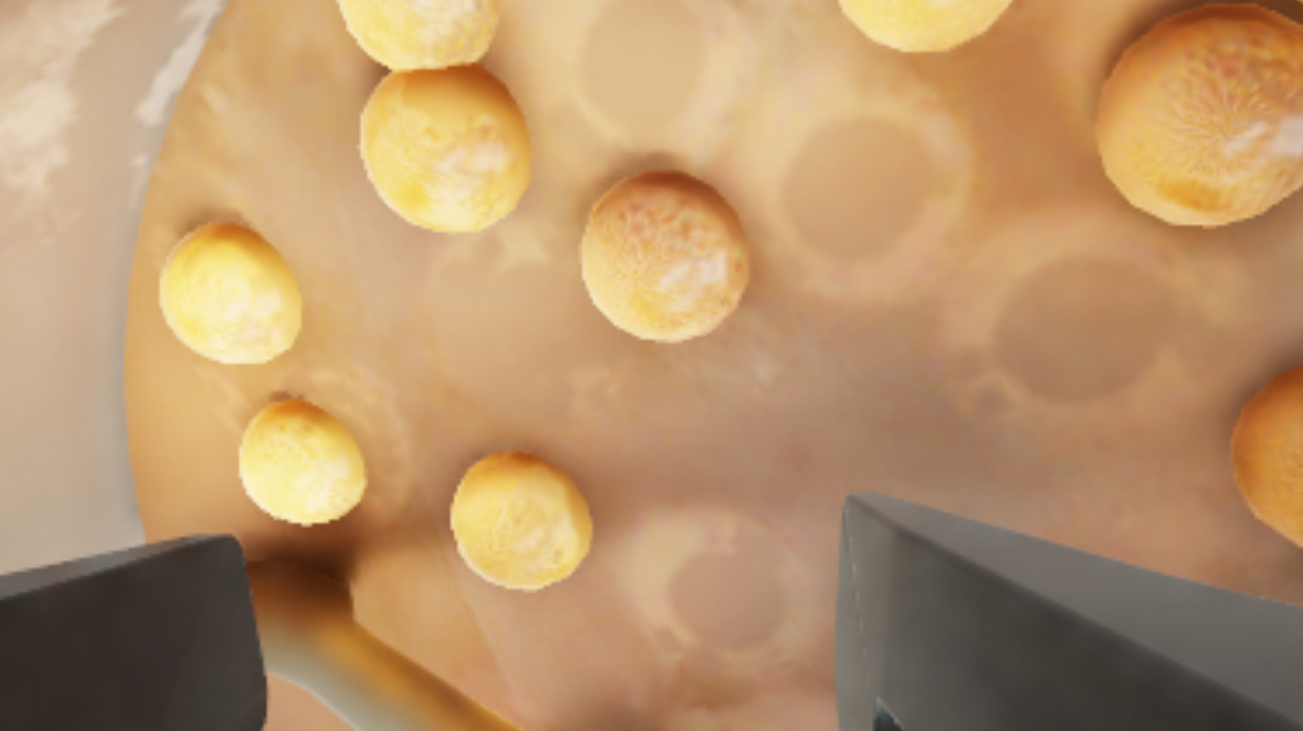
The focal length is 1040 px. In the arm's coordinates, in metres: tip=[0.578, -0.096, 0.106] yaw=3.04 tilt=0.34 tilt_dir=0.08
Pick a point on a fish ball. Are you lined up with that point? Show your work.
Fish ball: pixel (660, 230)
Where the gripper would land: (837, 236)
Error right in the picture ~ -0.023 m
Error up in the picture ~ 0.002 m
Picture right, in the arm's axes = (cos(yaw), sin(yaw)) = (cos(3.04), sin(3.04)) = (-0.995, 0.101)
Picture up, in the arm's axes = (-sin(yaw), cos(yaw)) = (-0.101, -0.995)
Move = error right * picture right + error up * picture up = -0.023 * (-0.995, 0.101) + 0.002 * (-0.101, -0.995) = (0.023, -0.004) m
Target = tip + move = (0.578, -0.096) + (0.023, -0.004) = (0.601, -0.100) m
Length of the move = sqrt(0.023**2 + (-0.004)**2) = 0.023 m
Lined up (within 0.02 m)? 0.023 >= 0.02, so no
